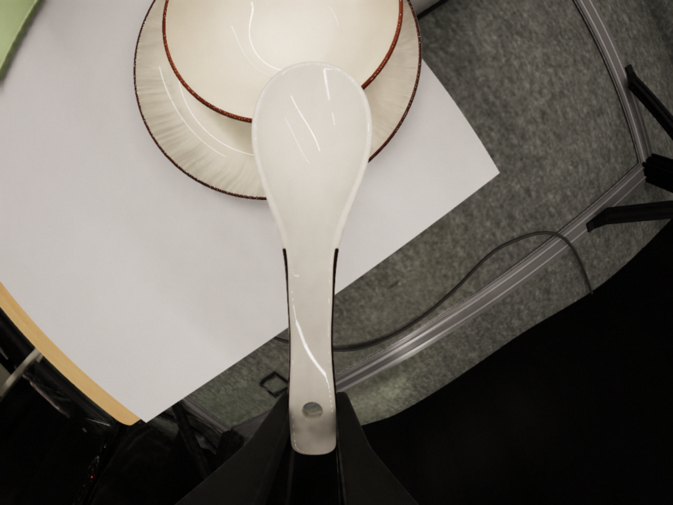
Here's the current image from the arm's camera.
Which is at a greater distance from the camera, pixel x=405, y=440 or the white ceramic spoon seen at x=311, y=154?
pixel x=405, y=440
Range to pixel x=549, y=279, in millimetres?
about 963 millimeters
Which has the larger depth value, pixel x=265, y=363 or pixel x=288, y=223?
pixel x=265, y=363
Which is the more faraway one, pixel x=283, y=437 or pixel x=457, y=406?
pixel x=457, y=406
